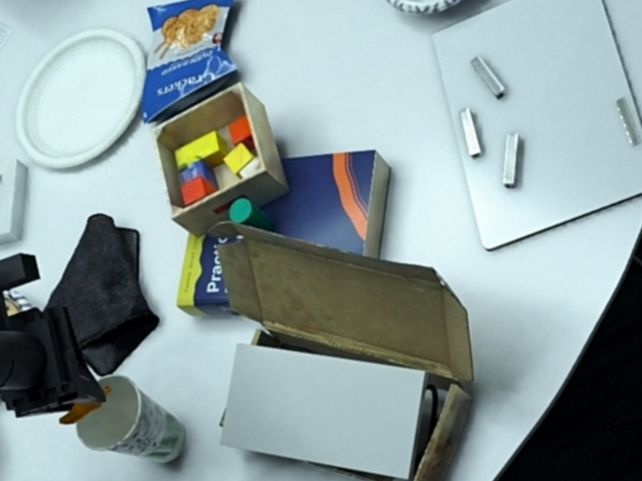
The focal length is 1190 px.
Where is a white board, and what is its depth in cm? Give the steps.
Position in the image: (554, 21)
Opposite edges: (456, 137), (627, 83)
Size in pixels = √((627 − 456)² + (137 − 83)²) = 179 px
True size ≈ 20.0 cm
Depth = focal length × true size / size in pixels = 1190 × 20.0 / 179 = 133.0 cm
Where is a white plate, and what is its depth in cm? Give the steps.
Position in the image: (68, 127)
Opposite edges: (25, 153), (135, 42)
Size in pixels = √((135 − 25)² + (153 − 42)²) = 156 px
True size ≈ 21.5 cm
Depth = focal length × true size / size in pixels = 1190 × 21.5 / 156 = 164.0 cm
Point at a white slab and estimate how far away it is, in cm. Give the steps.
Position in the image: (378, 434)
Opposite edges: (315, 462), (333, 357)
Size in pixels = √((333 − 315)² + (462 − 357)²) = 107 px
True size ≈ 11.3 cm
Depth = focal length × true size / size in pixels = 1190 × 11.3 / 107 = 125.7 cm
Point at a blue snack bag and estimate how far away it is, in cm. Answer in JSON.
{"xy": [185, 63], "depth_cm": 154.9}
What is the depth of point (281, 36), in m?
1.542
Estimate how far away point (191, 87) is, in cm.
153.0
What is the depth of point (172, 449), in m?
1.387
